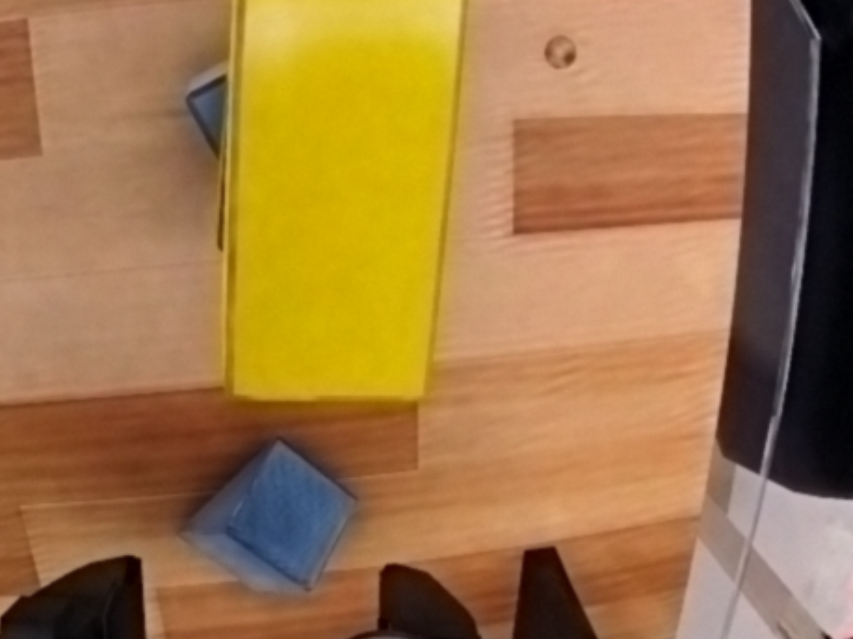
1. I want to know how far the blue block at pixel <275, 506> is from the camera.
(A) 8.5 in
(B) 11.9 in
(A) 8.5 in
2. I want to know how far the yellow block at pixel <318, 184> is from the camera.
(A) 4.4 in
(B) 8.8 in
(A) 4.4 in
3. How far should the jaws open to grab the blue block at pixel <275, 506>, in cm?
3.2 cm.
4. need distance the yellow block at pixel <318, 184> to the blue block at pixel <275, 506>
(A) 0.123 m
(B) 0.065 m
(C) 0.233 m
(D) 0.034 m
(A) 0.123 m
